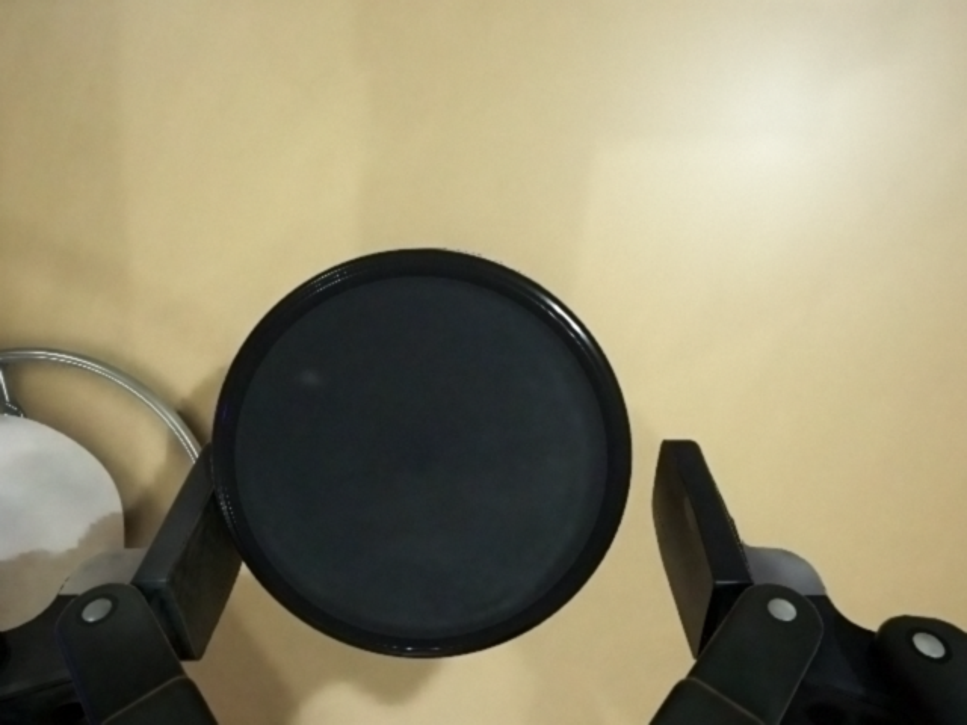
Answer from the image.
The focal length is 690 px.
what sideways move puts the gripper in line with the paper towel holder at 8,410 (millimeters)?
160 millimeters to the left

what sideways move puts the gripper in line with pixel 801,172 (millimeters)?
115 millimeters to the right

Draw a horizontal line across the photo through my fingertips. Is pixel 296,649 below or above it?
below

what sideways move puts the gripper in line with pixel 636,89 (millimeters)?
58 millimeters to the right

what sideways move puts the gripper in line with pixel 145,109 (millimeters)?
107 millimeters to the left

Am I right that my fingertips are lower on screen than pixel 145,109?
yes

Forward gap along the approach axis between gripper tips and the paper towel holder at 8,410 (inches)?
~2.8 inches

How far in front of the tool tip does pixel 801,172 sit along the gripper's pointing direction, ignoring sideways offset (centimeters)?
~11.1 centimeters

